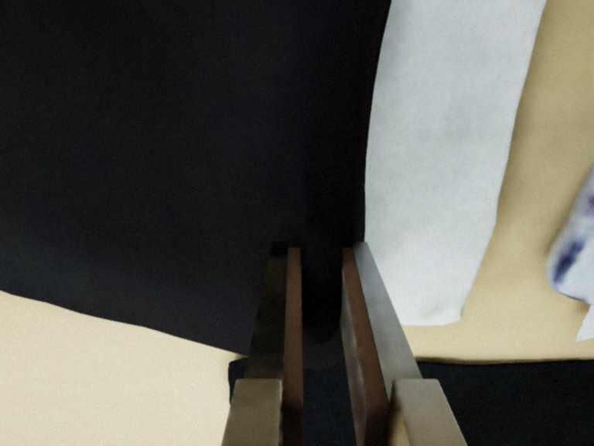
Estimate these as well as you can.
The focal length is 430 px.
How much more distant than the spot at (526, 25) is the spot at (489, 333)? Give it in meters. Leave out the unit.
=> 0.112
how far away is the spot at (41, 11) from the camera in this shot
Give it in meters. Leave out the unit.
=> 0.118
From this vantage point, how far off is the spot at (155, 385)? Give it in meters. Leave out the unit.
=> 0.269
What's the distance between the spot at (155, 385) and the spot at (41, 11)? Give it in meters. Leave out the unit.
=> 0.221
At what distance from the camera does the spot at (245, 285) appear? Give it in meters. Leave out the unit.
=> 0.131
